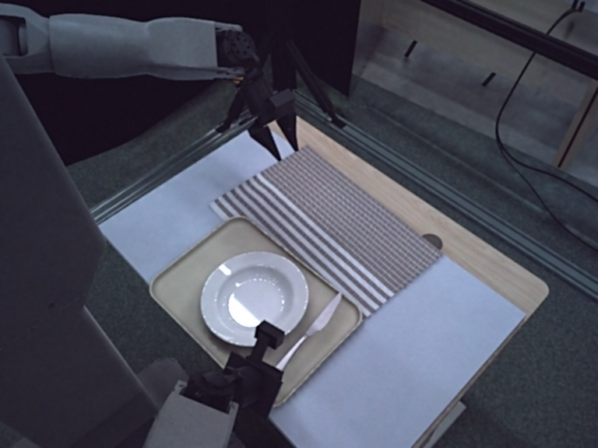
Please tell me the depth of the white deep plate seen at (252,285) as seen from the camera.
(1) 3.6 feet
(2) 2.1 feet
1
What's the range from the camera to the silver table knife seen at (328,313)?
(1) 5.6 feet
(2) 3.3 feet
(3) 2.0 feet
2
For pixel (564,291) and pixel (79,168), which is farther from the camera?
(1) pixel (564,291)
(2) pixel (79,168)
2
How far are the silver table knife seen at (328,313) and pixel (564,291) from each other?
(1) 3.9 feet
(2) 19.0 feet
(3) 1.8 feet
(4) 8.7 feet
1
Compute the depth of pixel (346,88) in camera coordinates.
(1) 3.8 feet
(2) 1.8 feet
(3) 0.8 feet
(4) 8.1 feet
4
